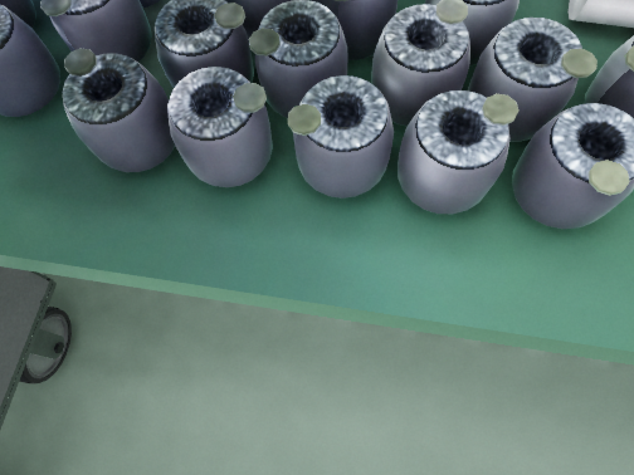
- Ranking pixel 571,432 and pixel 598,321 by distance from the camera, which comes out farther?
- pixel 571,432
- Who's closer to the camera, pixel 586,327 or pixel 557,453?
- pixel 586,327
- If you stretched a string from pixel 586,327 straight to pixel 327,243, how long would it be?
- around 13.4 centimeters
- Which of pixel 327,243 or pixel 198,309 is the shorter distance from the camera?
- pixel 327,243
- Checking: how far is pixel 198,309 from pixel 571,432?
- around 76.3 centimeters
- Please determine how far apart pixel 557,453 and pixel 598,321 are.
- around 80.5 centimeters
- What's the camera's distance to pixel 388,474?
- around 88.9 centimeters
